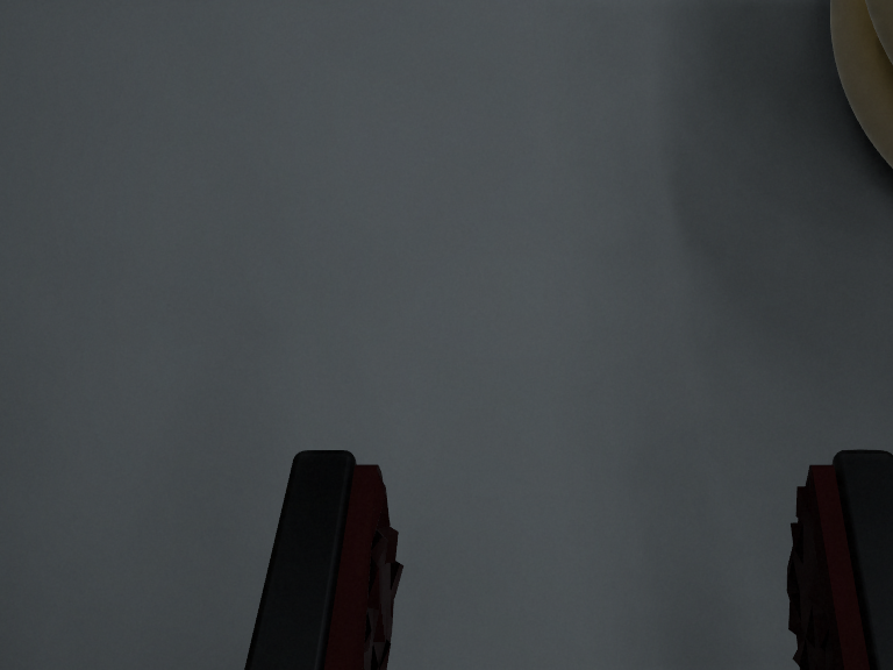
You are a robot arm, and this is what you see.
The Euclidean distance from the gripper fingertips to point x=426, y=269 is 18.1 centimetres.
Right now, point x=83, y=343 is 20.4 centimetres from the gripper tips.
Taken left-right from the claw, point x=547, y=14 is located 0.8 centimetres left.
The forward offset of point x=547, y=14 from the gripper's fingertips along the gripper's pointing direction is 19.9 centimetres.
